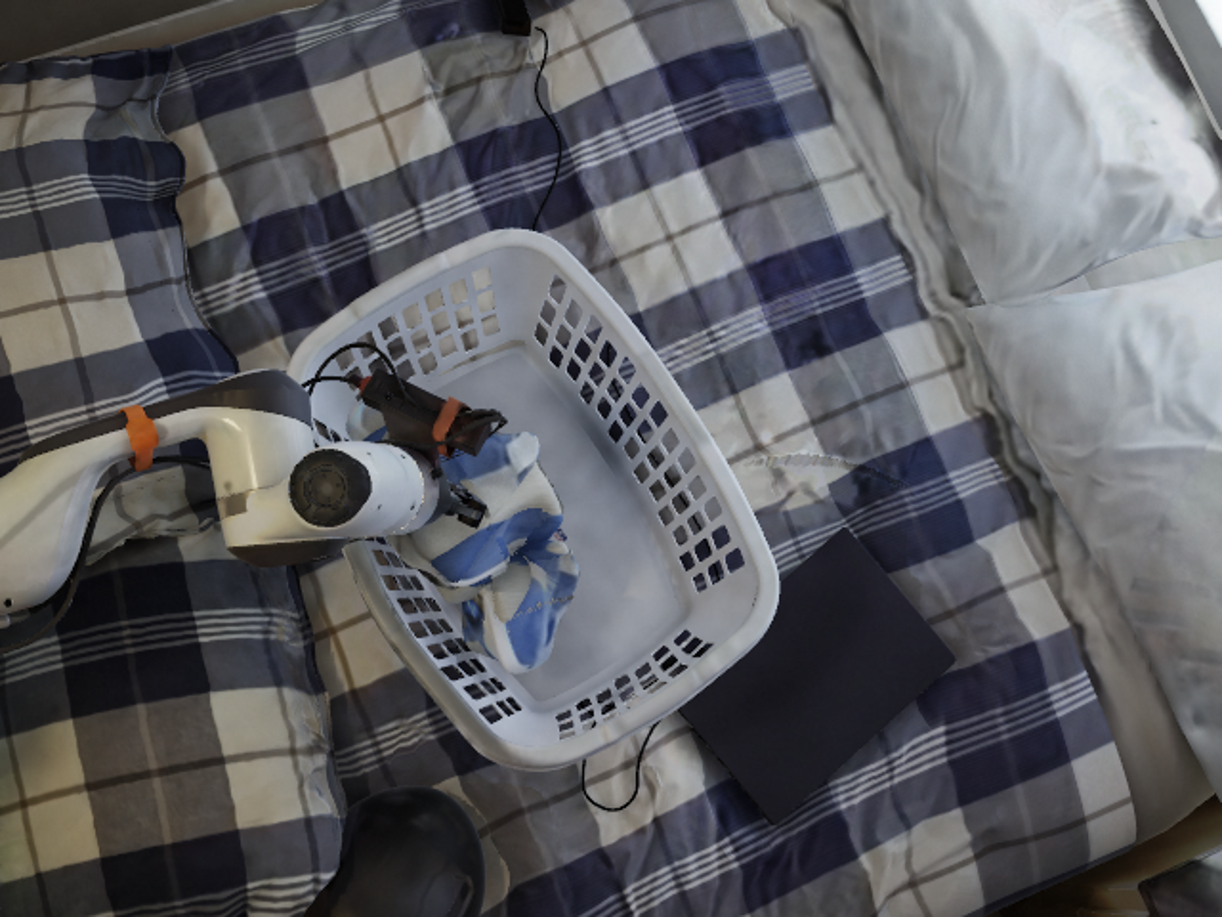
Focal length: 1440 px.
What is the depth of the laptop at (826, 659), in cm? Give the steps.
Physical span ≈ 33.7 cm
Endpoints: (718, 759), (901, 592)
Span in pixels = √((901 − 718)² + (759 − 592)²) = 248 px
Depth = focal length × physical span ÷ span in pixels = 1440 × 33.7 ÷ 248 = 195.7 cm
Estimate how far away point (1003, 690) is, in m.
1.909
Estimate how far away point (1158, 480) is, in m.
1.928
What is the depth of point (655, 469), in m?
1.936
